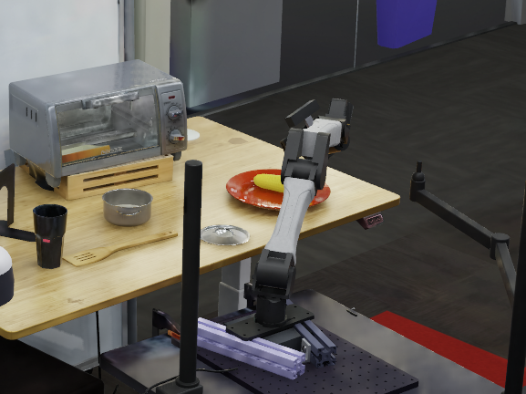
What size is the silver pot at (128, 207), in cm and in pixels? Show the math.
True span: about 11.4 cm
Opposite edges: (103, 207), (151, 207)
Apparent span = 151 - 103 = 48 px
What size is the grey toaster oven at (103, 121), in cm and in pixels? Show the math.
True span: about 44.4 cm
Opposite edges: (9, 139), (185, 107)
Apparent span = sqrt((185 - 9)^2 + (139 - 107)^2) = 179 px
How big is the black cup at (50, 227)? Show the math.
True span: about 14.4 cm
Opposite edges: (50, 204), (50, 269)
Apparent span = 269 - 204 = 65 px
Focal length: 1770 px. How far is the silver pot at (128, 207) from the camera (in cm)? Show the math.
Distance from the camera = focal length * true span / apparent span = 1770 * 11.4 / 48 = 420.4 cm
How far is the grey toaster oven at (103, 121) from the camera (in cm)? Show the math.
Distance from the camera = focal length * true span / apparent span = 1770 * 44.4 / 179 = 439.0 cm
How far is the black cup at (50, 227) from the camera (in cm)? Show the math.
Distance from the camera = focal length * true span / apparent span = 1770 * 14.4 / 65 = 392.1 cm
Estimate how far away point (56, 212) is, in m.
3.942
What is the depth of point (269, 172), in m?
4.461
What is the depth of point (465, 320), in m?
5.649
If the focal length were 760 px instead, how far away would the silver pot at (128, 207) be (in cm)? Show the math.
Distance from the camera = focal length * true span / apparent span = 760 * 11.4 / 48 = 180.5 cm
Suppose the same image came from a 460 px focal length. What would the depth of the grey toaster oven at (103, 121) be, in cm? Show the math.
Distance from the camera = focal length * true span / apparent span = 460 * 44.4 / 179 = 114.1 cm
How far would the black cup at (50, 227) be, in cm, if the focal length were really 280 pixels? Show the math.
Distance from the camera = focal length * true span / apparent span = 280 * 14.4 / 65 = 62.0 cm
